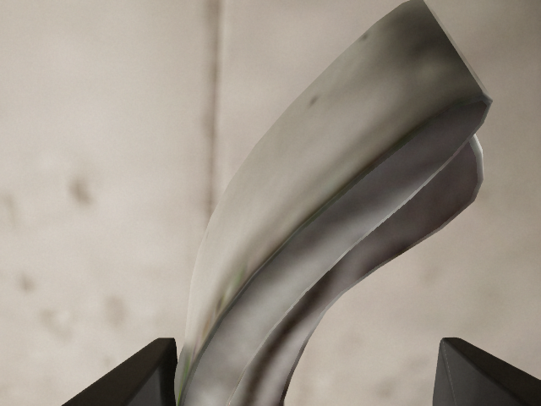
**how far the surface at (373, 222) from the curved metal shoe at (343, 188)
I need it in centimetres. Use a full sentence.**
The curved metal shoe at (343, 188) lies at a distance from the surface at (373, 222) of about 0.5 centimetres.

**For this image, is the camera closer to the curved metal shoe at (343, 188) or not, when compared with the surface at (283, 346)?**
Yes.

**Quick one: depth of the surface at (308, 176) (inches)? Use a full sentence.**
The distance from the camera to the surface at (308, 176) is 2.7 inches.

